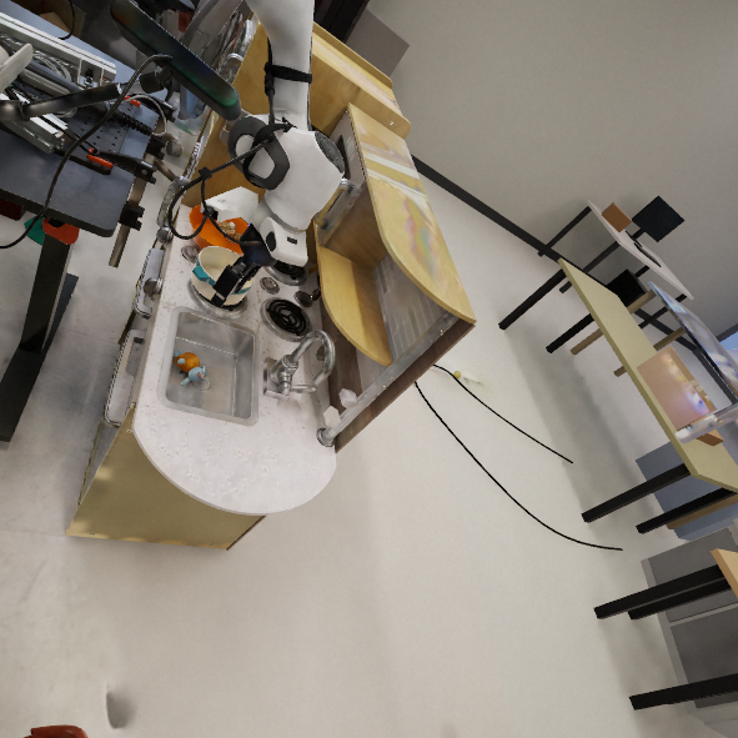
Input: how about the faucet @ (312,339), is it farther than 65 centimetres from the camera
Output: yes
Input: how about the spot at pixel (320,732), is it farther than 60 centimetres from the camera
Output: yes
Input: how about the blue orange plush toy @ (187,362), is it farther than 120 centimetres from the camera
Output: no
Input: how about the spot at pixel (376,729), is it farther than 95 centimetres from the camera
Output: yes
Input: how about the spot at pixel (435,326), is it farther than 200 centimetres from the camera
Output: no
